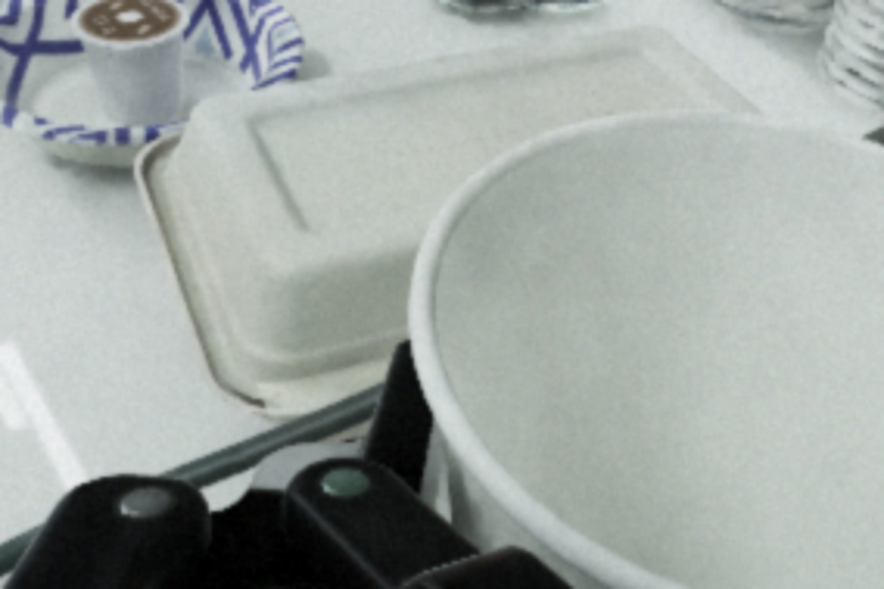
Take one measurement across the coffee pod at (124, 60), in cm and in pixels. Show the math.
Physical size ≈ 4.0 cm
Opposite edges: (87, 60), (183, 60)
Size in pixels = 183 - 87 = 96 px
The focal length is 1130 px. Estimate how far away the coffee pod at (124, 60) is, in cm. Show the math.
Depth = focal length × physical size / size in pixels = 1130 × 4.0 / 96 = 47.1 cm
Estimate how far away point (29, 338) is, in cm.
40.6
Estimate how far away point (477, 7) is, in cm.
61.4
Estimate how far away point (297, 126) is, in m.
0.394
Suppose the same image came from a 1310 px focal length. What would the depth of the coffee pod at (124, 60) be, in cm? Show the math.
Depth = focal length × physical size / size in pixels = 1310 × 4.0 / 96 = 54.6 cm
